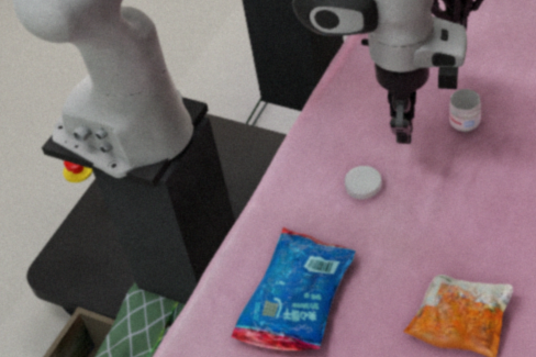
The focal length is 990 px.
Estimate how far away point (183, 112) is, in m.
1.536
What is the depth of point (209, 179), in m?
1.635
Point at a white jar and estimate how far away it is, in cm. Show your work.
Pixel: (467, 101)
Endpoints: (465, 89), (465, 131)
Apparent size = 131 - 89 = 42 px
Physical size ≈ 6.6 cm
Distance from the camera = focal length × physical size / apparent size = 990 × 6.6 / 42 = 155.6 cm
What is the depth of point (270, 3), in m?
1.895
